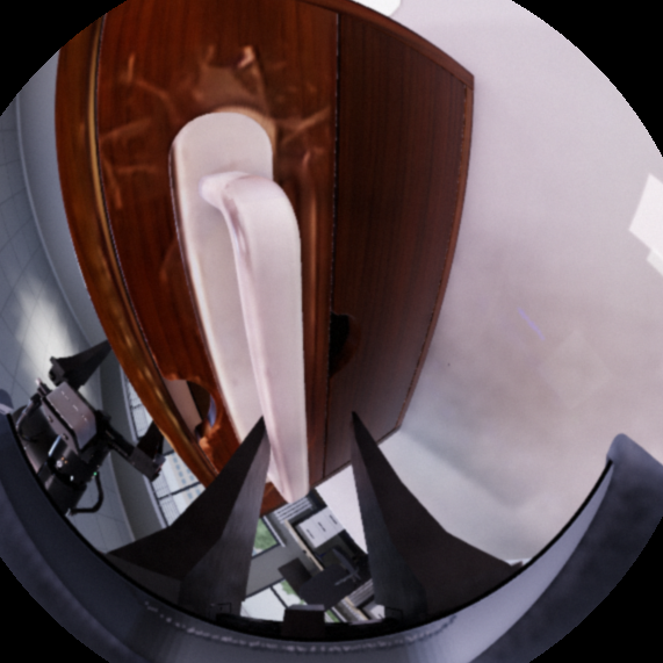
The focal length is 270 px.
dist the surface at (196, 431) to the brown wooden drawer box @ (319, 213)?
(1) 11.9cm (2) 42.5cm (3) 18.2cm (4) 27.8cm
1
Would the surface at (391, 427) be more than 62cm from the camera in this shot?
(1) No (2) Yes
1
I want to know how far the surface at (382, 178) is from the surface at (208, 452).
(1) 9.0cm (2) 5.0cm (3) 2.8cm (4) 16.2cm
4
What is the depth separation between the brown wooden drawer box @ (319, 213) and the surface at (208, 452), the farther of the two, in cm?
2.4cm
The surface at (391, 427) from the surface at (274, 173), distance?
(1) 15.4cm (2) 90.2cm (3) 27.7cm (4) 50.0cm
3
Can you tell me which is farther away, the surface at (514, 524) or the surface at (196, 431)?
(1) the surface at (514, 524) (2) the surface at (196, 431)
1
